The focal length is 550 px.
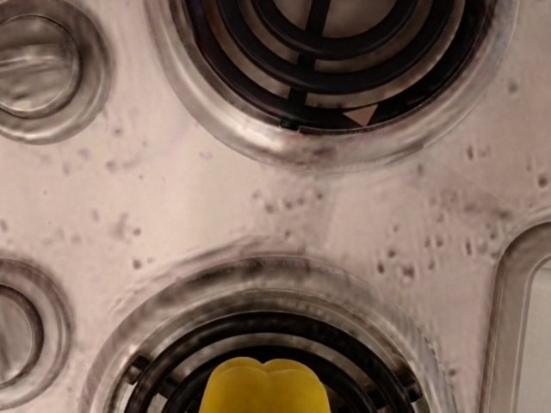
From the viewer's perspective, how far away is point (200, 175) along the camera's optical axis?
198 mm

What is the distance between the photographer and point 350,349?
0.178 m

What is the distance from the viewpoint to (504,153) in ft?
0.649

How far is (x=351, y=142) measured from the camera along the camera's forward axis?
0.188 m

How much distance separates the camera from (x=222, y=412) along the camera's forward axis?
142mm

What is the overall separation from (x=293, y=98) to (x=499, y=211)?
8.5 centimetres

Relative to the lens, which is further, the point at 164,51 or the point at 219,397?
the point at 164,51

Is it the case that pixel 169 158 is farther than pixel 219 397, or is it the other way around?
pixel 169 158

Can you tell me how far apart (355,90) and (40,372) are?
14.5cm

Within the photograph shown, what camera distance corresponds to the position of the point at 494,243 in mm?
197

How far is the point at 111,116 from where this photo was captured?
19.9cm

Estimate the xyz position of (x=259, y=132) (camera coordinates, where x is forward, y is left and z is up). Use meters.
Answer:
(0.188, 0.005, 0.026)

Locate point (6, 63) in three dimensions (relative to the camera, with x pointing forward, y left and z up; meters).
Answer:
(0.179, 0.088, 0.047)

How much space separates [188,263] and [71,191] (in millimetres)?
50

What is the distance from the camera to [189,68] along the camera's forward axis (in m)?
0.189

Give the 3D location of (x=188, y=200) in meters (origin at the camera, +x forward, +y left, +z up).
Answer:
(0.198, 0.031, 0.002)

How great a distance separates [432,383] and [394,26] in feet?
0.396

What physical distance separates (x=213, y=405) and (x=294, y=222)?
0.074 metres

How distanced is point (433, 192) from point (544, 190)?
0.040 meters

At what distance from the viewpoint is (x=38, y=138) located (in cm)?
19.4
